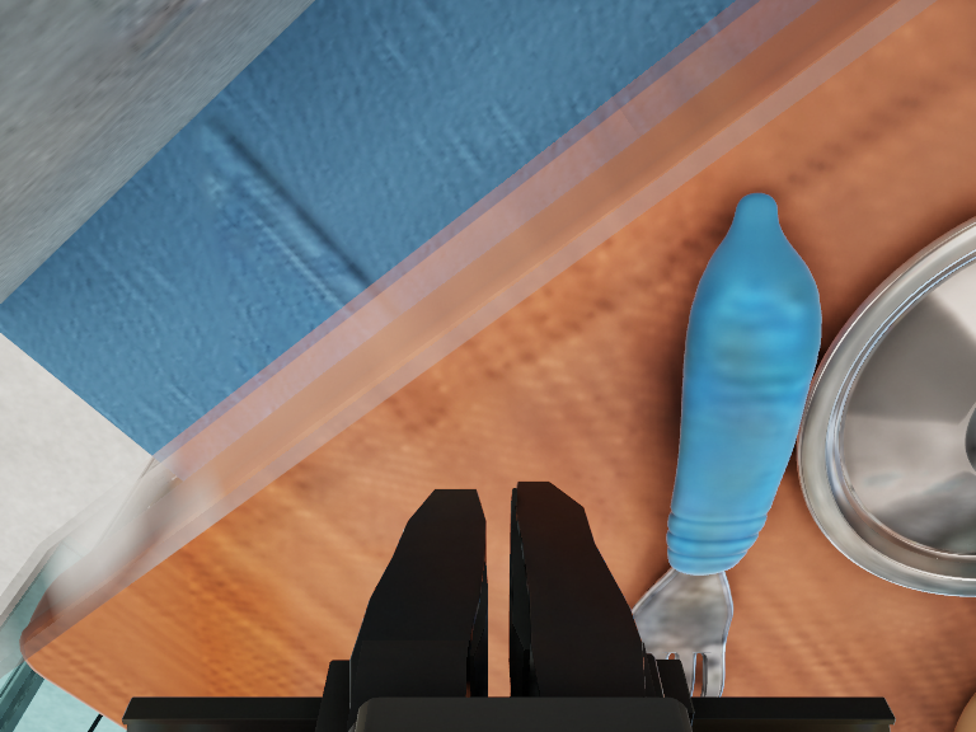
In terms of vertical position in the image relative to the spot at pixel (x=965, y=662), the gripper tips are further up.
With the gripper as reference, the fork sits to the right.
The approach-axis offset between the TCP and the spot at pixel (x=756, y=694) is 3cm.
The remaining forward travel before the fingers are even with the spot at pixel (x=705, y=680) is 3cm.
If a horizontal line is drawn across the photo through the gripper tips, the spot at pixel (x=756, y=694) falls below it.
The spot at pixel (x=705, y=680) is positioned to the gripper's right.
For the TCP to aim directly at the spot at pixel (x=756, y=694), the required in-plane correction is 7cm right and 8cm down.
